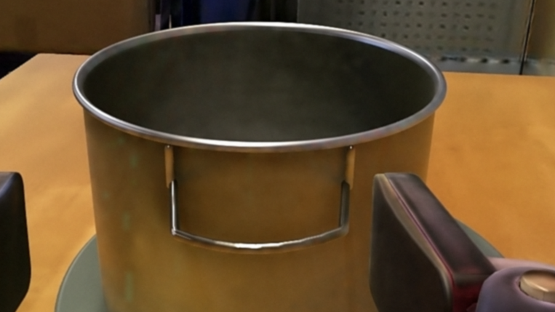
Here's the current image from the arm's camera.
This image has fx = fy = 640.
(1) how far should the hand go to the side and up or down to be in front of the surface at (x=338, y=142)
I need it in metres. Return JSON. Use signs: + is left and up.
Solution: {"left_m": -0.026, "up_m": 0.009}
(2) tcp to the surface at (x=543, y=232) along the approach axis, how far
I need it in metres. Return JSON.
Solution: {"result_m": 0.174}
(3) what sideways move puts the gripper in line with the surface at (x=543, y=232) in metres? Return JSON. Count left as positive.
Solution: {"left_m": -0.151}
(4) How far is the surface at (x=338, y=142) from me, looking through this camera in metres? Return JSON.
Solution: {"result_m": 0.126}
